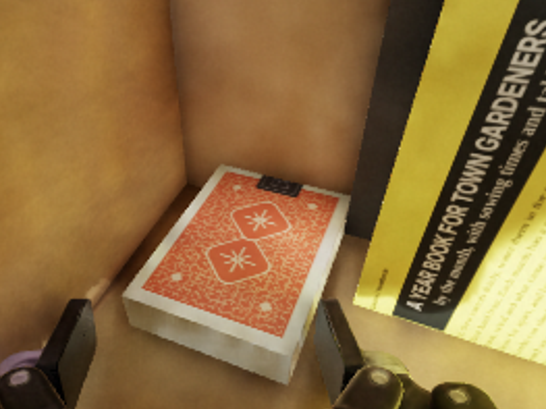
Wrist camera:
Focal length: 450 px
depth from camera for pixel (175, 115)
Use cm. The depth of pixel (175, 115) is 20.9 cm.
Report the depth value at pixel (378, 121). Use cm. Measured from the camera, pixel (378, 121) is 17.2 cm away.
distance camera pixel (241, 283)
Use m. From the viewpoint of this photo, pixel (241, 283) is 0.165 m away.
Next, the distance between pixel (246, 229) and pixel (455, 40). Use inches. The segment joining pixel (246, 229) and pixel (455, 40) has a length of 3.9 in.
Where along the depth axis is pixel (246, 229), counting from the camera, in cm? From where the picture was taken, pixel (246, 229) is about 18.8 cm away.
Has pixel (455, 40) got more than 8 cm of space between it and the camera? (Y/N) Y
